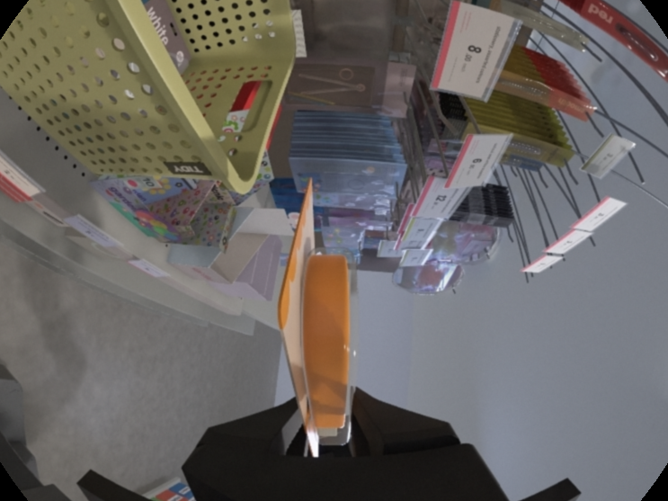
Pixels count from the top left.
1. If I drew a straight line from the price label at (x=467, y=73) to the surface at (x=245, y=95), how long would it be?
27.0 cm
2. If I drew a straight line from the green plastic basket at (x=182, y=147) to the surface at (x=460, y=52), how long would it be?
21.7 cm
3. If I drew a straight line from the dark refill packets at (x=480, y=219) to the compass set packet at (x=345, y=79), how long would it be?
37.5 cm
